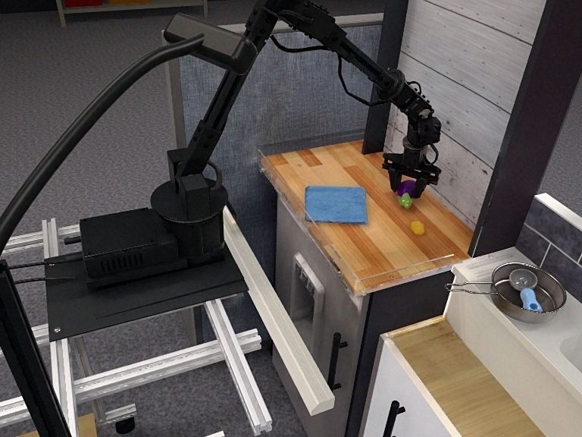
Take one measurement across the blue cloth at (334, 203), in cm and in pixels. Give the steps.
Physical span ≈ 10.4 cm
Endpoints: (305, 203), (365, 205)
Span in pixels = √((365 − 305)² + (205 − 203)²) = 60 px
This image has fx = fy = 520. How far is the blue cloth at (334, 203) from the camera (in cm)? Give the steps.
Distance = focal length × physical span / span in pixels = 520 × 10.4 / 60 = 90.1 cm
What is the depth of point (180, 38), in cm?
44.4
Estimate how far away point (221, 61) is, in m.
0.426
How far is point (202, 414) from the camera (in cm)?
122.7
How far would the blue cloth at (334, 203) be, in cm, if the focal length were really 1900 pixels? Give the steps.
Distance = focal length × physical span / span in pixels = 1900 × 10.4 / 60 = 329.3 cm
